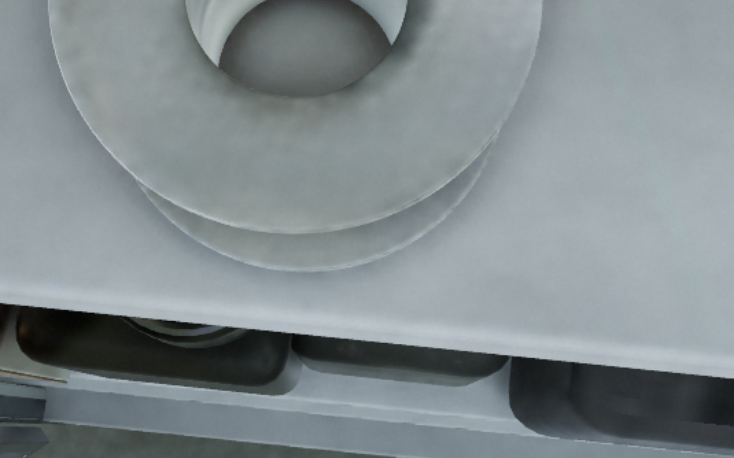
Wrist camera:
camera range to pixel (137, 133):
0.123 m.
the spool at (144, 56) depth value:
0.125 m.
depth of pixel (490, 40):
0.125 m.
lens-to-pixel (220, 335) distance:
0.410 m.
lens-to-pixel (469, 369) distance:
0.457 m.
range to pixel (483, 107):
0.124 m.
